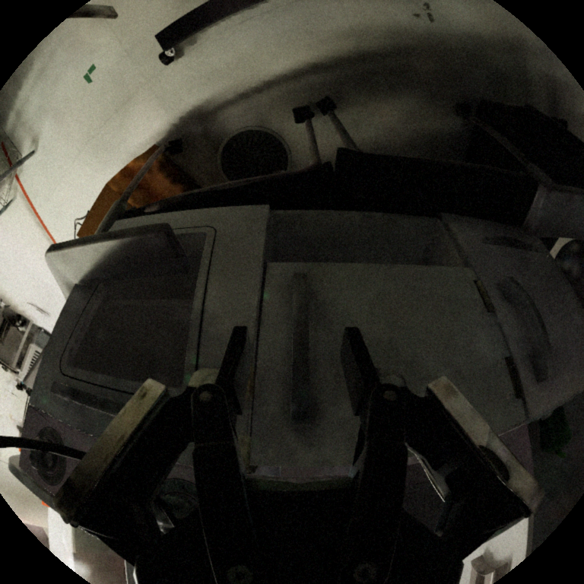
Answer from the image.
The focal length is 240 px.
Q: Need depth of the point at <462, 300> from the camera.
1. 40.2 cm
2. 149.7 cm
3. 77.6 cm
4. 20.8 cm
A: 4
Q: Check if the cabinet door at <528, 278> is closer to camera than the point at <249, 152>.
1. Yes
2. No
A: 1
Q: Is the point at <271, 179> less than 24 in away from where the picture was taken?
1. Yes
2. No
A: 1
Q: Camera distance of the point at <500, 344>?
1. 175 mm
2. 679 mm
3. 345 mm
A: 1
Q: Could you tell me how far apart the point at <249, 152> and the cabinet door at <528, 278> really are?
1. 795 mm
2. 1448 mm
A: 1
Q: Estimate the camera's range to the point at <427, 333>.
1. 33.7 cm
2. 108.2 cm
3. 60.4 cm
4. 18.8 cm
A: 4
